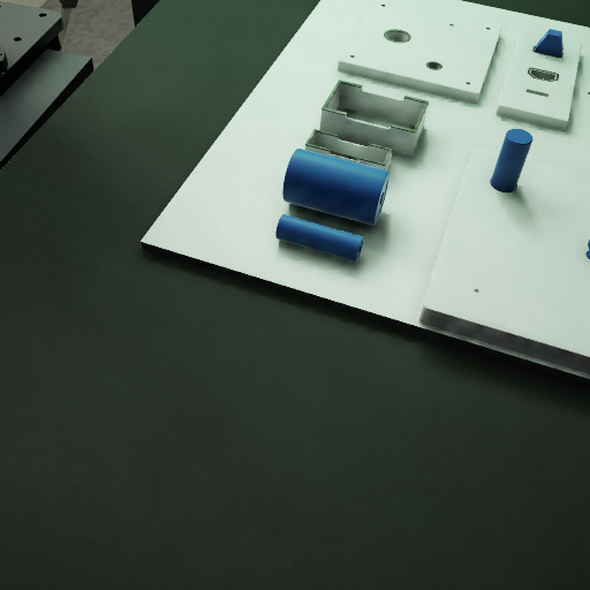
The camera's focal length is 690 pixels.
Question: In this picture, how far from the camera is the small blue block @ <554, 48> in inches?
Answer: Approx. 21.4 inches.

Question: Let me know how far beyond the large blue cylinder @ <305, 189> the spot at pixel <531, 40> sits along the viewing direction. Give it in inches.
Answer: Approx. 6.1 inches.

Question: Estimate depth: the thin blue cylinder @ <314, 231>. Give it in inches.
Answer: Approx. 15.5 inches.

